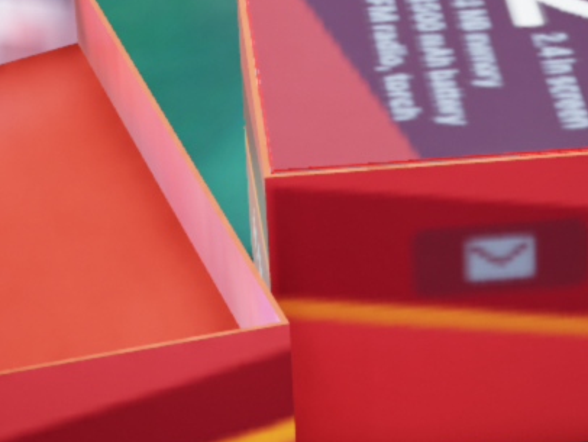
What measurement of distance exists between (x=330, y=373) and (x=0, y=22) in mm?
104

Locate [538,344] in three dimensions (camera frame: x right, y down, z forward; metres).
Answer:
(0.039, 0.020, 0.528)

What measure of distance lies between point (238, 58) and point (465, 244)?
17.2 centimetres

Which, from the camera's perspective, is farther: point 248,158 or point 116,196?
point 248,158

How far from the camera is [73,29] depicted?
0.595m

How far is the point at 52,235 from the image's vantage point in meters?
0.534

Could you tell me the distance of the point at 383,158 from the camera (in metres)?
0.515

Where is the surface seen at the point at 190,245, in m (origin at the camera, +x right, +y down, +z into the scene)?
(-0.016, 0.004, 0.523)

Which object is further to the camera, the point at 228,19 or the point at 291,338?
the point at 228,19

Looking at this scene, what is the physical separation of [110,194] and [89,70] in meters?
0.049

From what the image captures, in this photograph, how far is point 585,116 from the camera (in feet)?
1.722

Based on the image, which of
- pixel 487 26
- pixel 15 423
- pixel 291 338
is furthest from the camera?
pixel 487 26

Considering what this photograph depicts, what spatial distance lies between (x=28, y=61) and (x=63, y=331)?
0.098 meters

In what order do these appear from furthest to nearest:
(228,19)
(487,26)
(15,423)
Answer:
1. (228,19)
2. (487,26)
3. (15,423)

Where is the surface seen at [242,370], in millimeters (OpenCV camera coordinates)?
(-7, 21, 471)

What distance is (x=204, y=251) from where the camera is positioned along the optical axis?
0.515m

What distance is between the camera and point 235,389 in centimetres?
47.2

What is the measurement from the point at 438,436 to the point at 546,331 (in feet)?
0.083

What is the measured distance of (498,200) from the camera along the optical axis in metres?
0.516

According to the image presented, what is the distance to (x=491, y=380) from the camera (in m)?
0.531

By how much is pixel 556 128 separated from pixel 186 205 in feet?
0.197

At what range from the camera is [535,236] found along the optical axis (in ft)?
1.705

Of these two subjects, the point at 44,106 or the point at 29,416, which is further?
the point at 44,106
